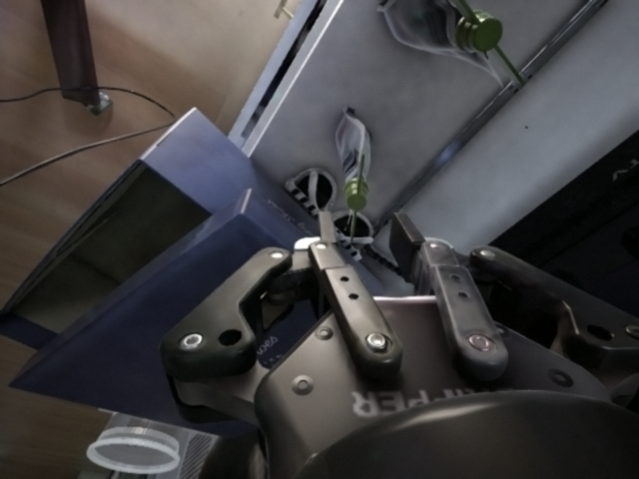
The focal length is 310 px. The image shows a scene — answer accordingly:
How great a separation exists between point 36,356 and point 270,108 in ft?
1.302

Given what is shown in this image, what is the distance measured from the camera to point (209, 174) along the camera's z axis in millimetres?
240

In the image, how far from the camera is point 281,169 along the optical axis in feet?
1.052

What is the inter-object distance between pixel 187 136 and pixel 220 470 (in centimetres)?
52.4

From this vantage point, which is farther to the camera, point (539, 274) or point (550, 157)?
point (550, 157)

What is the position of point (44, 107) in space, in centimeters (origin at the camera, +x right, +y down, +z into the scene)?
(-75.9, -36.5, 85.4)

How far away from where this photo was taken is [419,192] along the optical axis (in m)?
0.339

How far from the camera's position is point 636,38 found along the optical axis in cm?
25.4

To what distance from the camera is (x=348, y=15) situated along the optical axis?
242 mm

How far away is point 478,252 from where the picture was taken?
0.402ft

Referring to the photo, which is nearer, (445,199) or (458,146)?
(458,146)

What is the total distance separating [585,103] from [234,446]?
2.171 ft

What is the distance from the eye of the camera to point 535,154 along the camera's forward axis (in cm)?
31.4

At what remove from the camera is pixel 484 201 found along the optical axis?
1.139 ft

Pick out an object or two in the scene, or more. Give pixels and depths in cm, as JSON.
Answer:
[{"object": "white sunglasses", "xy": [319, 186], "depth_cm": 32.9}, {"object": "snack pouch", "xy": [355, 137], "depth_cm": 22.2}]

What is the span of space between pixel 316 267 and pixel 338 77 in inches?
8.59

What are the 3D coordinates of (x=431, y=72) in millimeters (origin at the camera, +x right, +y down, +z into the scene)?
(97, -144, 267)

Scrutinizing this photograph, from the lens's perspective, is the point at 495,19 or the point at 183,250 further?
the point at 183,250
